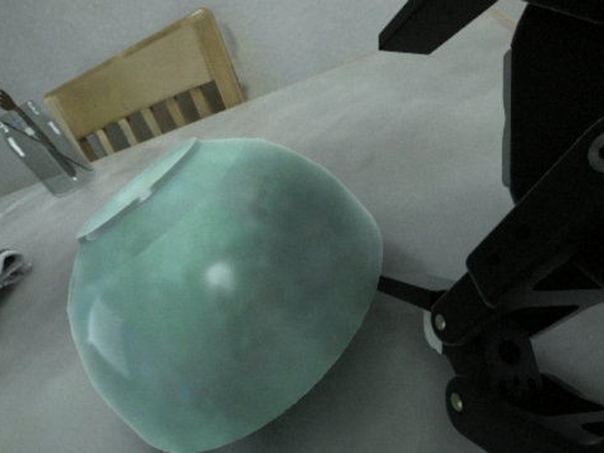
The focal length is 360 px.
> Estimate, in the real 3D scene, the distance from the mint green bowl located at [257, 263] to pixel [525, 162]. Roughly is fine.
0.07 metres
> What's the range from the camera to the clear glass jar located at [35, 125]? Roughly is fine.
0.49 metres
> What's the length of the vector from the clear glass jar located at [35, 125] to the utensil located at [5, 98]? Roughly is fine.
0.05 metres
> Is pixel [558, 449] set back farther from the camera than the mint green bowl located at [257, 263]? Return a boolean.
False
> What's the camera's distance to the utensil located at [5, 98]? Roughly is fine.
0.46 metres
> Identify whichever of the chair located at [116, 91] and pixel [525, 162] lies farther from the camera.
The chair located at [116, 91]
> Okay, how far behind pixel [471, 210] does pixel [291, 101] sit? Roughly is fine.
0.27 metres
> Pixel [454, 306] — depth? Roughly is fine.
0.09 metres
